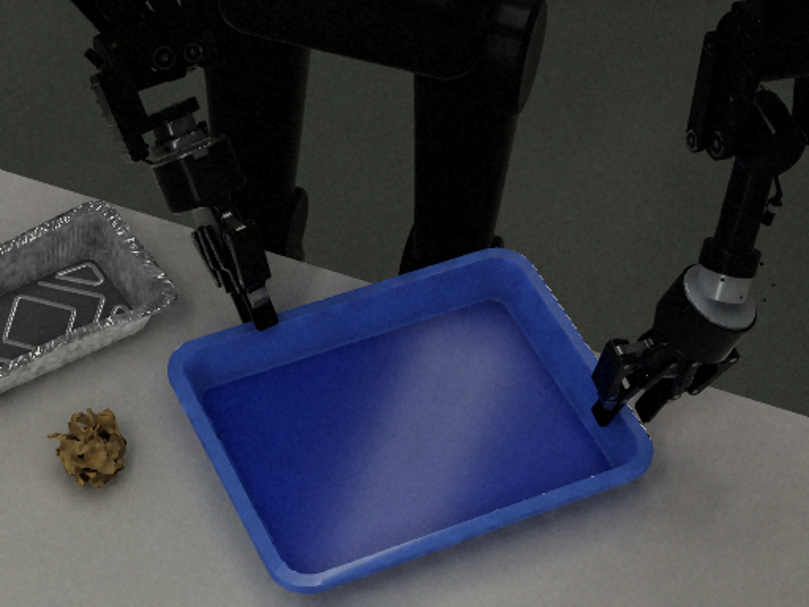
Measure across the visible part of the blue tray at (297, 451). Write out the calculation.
Physical size ≈ 36.5 cm
Opposite edges: (219, 479), (589, 347)
Apparent size = √((589 - 219)² + (479 - 347)²) = 393 px
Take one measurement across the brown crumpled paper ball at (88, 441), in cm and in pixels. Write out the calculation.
Physical size ≈ 6.9 cm
Opposite edges: (74, 412), (109, 482)
Apparent size = √((109 - 74)² + (482 - 412)²) = 78 px
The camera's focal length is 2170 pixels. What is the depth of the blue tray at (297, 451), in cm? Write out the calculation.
Distance = focal length × physical size / apparent size = 2170 × 36.5 / 393 = 201.5 cm
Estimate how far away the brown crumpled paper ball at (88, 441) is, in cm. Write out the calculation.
Distance = focal length × physical size / apparent size = 2170 × 6.9 / 78 = 192.0 cm
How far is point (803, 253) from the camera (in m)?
3.20
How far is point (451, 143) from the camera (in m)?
2.20
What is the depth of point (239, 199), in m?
2.36
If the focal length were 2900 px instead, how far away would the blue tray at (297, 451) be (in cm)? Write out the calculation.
Distance = focal length × physical size / apparent size = 2900 × 36.5 / 393 = 269.3 cm
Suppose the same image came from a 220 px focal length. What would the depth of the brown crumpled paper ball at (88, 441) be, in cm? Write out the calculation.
Distance = focal length × physical size / apparent size = 220 × 6.9 / 78 = 19.5 cm
